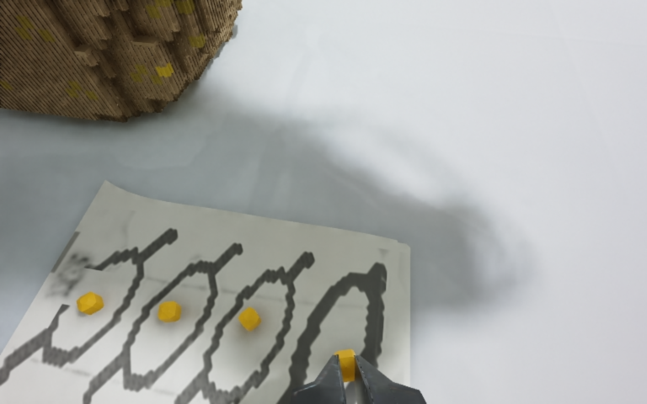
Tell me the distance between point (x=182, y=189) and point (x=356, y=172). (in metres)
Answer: roughly 0.103m
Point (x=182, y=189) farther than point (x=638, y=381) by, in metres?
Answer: roughly 0.053m
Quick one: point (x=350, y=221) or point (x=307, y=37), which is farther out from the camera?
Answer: point (x=307, y=37)
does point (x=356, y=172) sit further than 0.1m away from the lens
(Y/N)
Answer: Y
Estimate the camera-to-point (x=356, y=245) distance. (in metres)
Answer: roughly 0.166m
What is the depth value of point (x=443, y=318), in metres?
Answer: roughly 0.149m
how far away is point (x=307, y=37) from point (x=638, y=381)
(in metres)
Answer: roughly 0.292m
